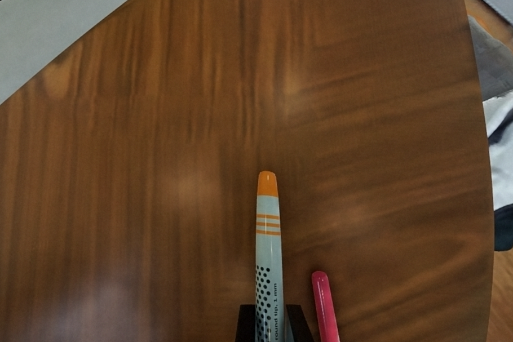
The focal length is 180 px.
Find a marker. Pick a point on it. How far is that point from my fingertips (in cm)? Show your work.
Where the fingertips would meet: pixel (269, 324), depth: about 8.3 cm
Marker: pixel (273, 270), depth: about 7.8 cm
Ahead = object depth - fingertip depth = 7.8 - 8.3 = -0.5 cm
Right of the fingertips: about 0.1 cm
Down from the fingertips: about -2.8 cm
Straight-line distance = sqrt(ahead^2 + right^2 + down^2) = sqrt((-0.5)^2 + 0.1^2 + (-2.8)^2) = 2.8 cm
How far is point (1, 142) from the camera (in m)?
0.12
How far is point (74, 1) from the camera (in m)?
0.41
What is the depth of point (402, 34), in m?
0.13
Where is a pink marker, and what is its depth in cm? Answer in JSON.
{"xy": [319, 289], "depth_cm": 10.2}
